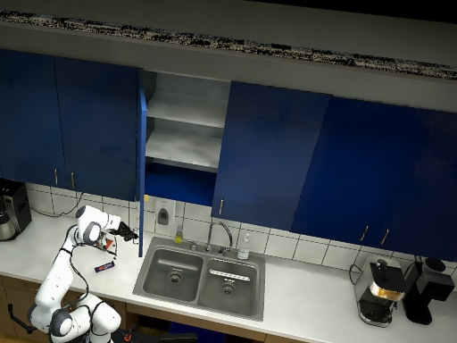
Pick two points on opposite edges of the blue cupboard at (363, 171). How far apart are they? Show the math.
Real size ≈ 43.3 cm
Edge pixels: (312, 156), (397, 182)
Apparent size = √((397 − 312)² + (182 − 156)²) = 89 px
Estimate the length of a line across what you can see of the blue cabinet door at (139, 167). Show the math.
Real size ≈ 88.4 cm
Edge pixels: (137, 244), (142, 75)
Apparent size = √((142 − 137)² + (244 − 75)²) = 169 px
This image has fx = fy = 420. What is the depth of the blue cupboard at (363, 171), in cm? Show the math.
Depth = focal length × real size / apparent size = 420 × 43.3 / 89 = 204.3 cm
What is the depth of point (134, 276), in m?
2.78
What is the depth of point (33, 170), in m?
2.54
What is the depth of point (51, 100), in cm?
223.6
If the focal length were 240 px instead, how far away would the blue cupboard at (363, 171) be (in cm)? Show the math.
Depth = focal length × real size / apparent size = 240 × 43.3 / 89 = 116.8 cm
